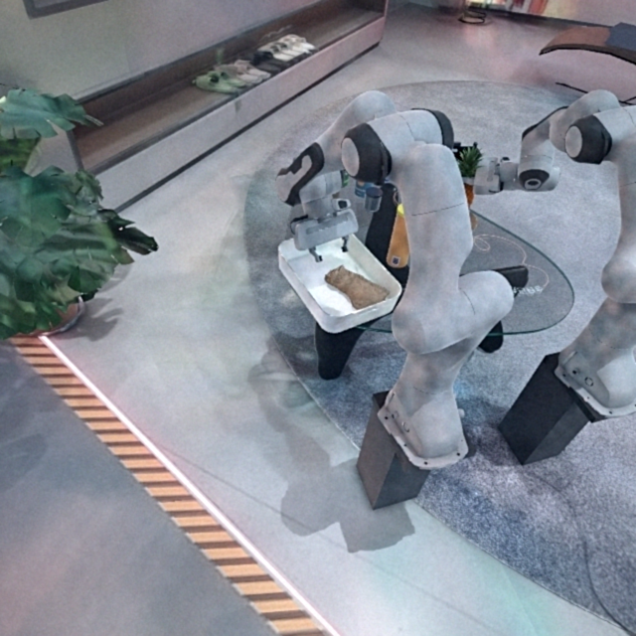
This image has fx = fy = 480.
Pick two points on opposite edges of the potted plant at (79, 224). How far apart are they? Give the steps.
True size ≈ 54.7 cm
Edges: (79, 168), (79, 317)
Size in the image = 317 − 168 = 149 px
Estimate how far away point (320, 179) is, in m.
1.21
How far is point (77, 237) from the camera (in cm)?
109.0
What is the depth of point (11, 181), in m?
1.00
